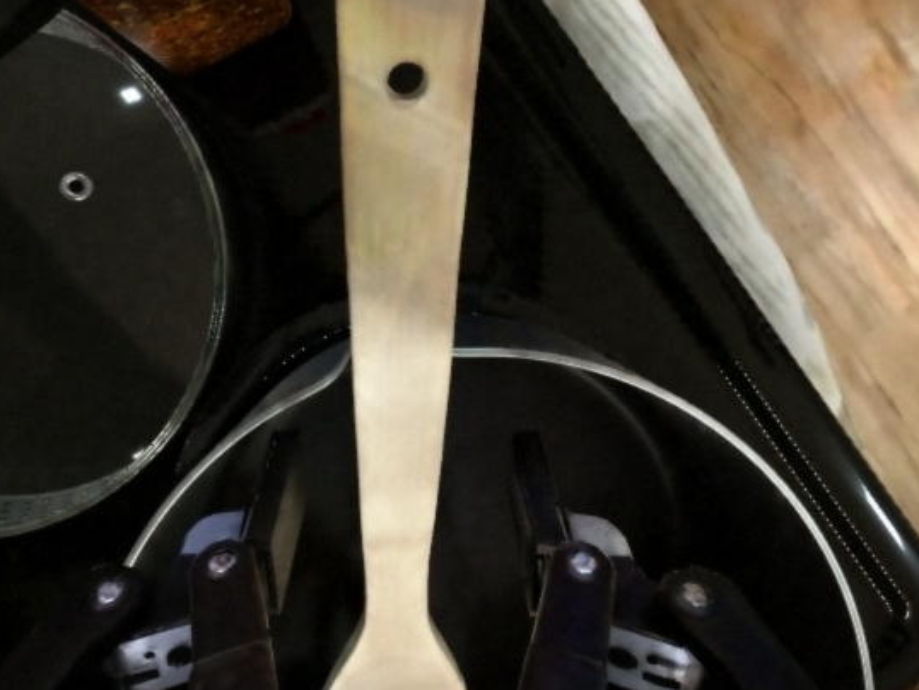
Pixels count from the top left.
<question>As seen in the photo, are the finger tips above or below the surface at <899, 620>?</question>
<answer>The finger tips appear above the surface at <899, 620> in the photo.</answer>
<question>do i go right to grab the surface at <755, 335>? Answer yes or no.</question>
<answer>Yes.</answer>
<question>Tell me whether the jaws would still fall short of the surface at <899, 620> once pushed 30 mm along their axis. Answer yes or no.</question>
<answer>Yes.</answer>
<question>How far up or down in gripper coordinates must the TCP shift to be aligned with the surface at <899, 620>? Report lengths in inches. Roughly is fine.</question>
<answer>It's 5 in down in the gripper's frame.</answer>
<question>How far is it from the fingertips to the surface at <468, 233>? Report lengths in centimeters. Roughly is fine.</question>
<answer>About 12 cm from the surface at <468, 233>.</answer>
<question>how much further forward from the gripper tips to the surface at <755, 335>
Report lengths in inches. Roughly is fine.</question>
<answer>About 4 in.</answer>
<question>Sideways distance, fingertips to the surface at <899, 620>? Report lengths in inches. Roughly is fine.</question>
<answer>My estimate is 8 in to the right.</answer>
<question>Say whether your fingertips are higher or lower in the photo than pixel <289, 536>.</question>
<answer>In the photo, the fingertips appear higher than pixel <289, 536>.</answer>
